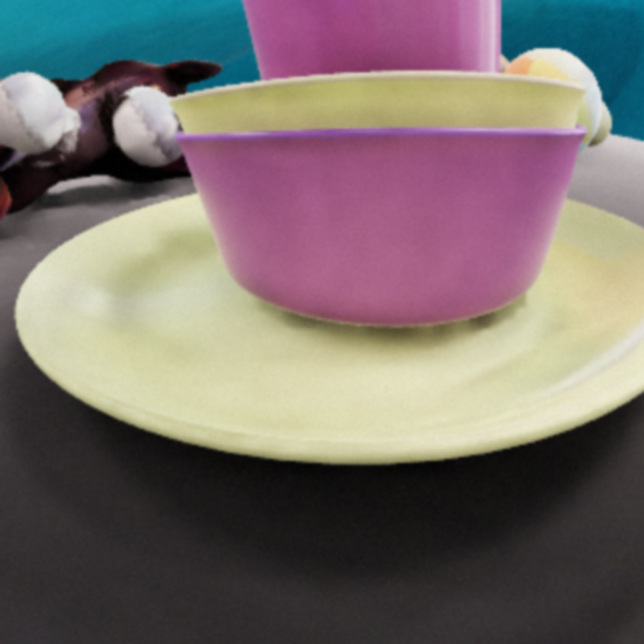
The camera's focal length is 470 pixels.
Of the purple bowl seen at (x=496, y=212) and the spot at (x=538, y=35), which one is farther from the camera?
spot at (x=538, y=35)
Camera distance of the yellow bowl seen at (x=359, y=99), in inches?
3.0
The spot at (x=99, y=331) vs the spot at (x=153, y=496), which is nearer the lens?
spot at (x=153, y=496)
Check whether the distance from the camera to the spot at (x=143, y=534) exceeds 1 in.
Yes.
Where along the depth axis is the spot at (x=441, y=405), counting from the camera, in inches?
3.3
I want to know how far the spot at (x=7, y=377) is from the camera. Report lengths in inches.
3.9
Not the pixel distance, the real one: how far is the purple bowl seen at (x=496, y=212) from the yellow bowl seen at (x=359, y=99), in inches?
1.4
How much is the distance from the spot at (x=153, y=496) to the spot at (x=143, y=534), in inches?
0.3
